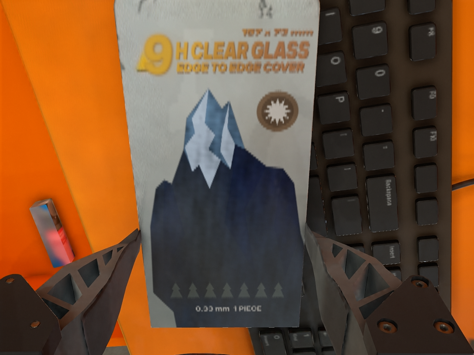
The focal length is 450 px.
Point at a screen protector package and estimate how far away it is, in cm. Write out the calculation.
Location: (203, 152)
Edges: (131, 163), (309, 163)
Apparent span = 309 - 131 = 178 px
True span ~ 7.4 cm
Depth = focal length * true span / apparent span = 450 * 7.4 / 178 = 18.7 cm
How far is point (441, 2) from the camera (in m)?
0.190
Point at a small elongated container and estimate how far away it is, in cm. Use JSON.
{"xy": [63, 253], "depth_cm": 43.8}
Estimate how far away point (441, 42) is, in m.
0.198
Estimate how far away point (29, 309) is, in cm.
12.7
